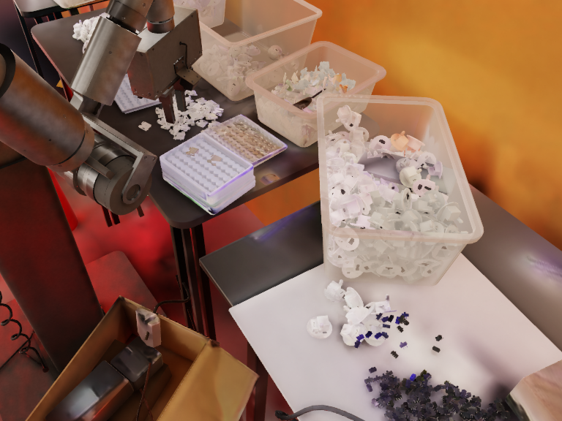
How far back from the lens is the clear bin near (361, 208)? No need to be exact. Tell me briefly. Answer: Roughly 0.67 meters.
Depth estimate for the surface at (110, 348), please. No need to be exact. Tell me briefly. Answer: Roughly 0.90 meters.
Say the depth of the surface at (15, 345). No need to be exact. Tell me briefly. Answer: Close to 1.38 meters.
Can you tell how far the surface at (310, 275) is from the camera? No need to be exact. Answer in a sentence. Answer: It's roughly 0.73 meters from the lens.
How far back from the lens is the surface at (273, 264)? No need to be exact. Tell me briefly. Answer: 0.75 meters.
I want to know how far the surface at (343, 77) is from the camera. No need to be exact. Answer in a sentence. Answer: It's 1.04 meters away.
